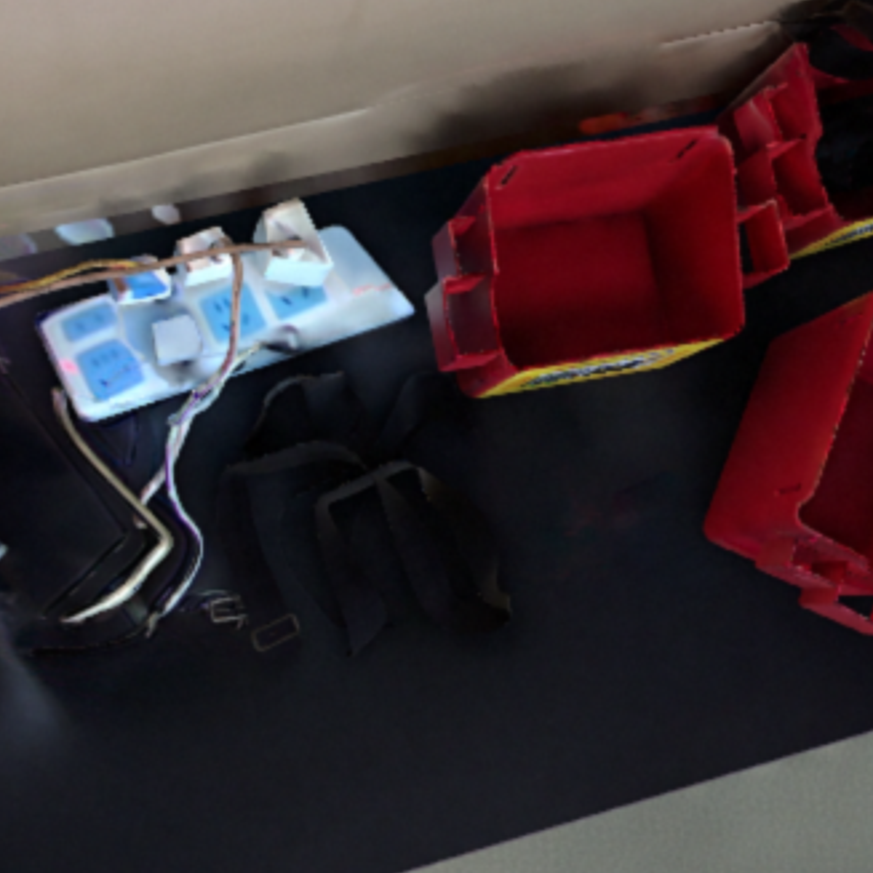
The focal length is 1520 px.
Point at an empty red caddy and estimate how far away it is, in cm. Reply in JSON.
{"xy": [511, 297], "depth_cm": 100.5}
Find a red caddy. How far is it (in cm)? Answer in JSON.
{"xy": [826, 156], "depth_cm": 96.2}
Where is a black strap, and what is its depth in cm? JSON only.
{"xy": [254, 596], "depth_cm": 94.6}
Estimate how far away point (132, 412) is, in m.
0.97
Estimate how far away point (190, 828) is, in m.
0.94
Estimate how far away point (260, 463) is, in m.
0.95
